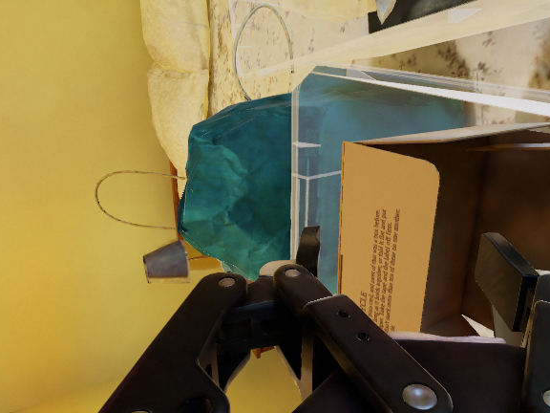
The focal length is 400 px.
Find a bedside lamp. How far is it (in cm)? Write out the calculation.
Position in the image: (157, 268)
Edge pixels: (176, 240), (176, 283)
Apparent size = 283 - 240 = 43 px
Actual size ≈ 21.2 cm
Distance from the camera = focal length × actual size / apparent size = 400 × 21.2 / 43 = 197.2 cm
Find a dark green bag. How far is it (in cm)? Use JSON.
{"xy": [220, 185], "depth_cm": 47.1}
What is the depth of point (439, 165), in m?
0.44
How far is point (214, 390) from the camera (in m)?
0.08
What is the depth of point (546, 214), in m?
0.45
